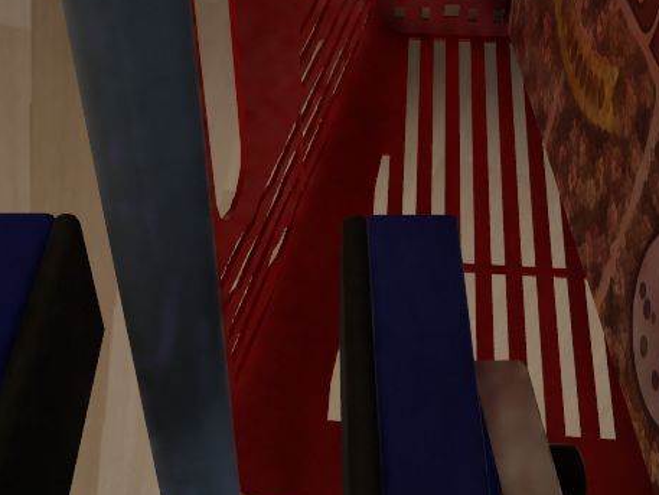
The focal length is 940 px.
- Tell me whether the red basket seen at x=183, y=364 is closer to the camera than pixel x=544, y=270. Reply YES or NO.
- YES.
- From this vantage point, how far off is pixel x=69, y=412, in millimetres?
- Looks like 94 mm.
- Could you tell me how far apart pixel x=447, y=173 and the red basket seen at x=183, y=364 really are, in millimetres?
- roughly 160 mm
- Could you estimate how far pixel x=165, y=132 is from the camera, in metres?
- It's 0.070 m away.
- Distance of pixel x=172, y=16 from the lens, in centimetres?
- 6.5 cm, roughly.
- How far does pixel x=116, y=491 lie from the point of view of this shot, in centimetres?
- Roughly 45.6 cm from the viewpoint.
